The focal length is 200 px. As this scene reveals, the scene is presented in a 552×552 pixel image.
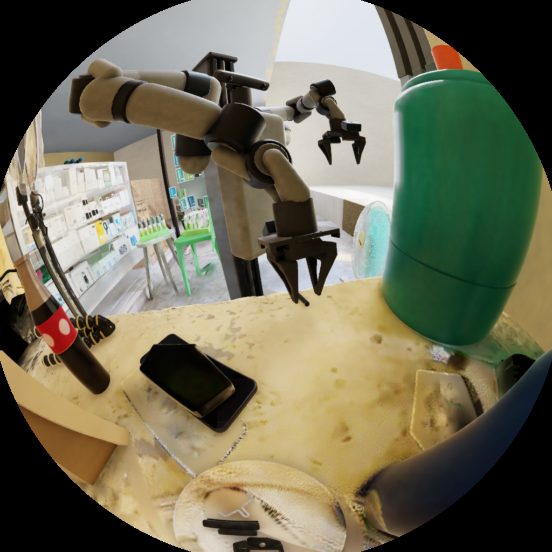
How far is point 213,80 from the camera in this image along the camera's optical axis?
0.27m

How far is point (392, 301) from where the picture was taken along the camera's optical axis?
11.16 inches

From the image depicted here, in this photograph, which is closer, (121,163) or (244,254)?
(244,254)

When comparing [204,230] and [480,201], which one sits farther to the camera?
[204,230]

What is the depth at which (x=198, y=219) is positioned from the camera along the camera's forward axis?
51.37 inches

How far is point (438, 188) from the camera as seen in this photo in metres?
0.15

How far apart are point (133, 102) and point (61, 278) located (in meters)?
0.61

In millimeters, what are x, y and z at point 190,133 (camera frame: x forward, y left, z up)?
(182, 104, 171)

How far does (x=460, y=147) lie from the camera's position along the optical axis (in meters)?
0.11

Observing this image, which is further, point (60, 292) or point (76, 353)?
point (60, 292)

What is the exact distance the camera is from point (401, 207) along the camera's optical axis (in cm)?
22.7

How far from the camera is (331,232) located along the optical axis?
249 millimetres

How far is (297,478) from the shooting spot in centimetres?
10.5

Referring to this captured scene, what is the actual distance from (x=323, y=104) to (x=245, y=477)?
74.8 cm

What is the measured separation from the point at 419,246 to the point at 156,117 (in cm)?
35.9

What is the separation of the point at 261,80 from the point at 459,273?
653 millimetres

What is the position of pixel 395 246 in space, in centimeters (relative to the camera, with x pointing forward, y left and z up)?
(26.5, -18.3, 4.6)
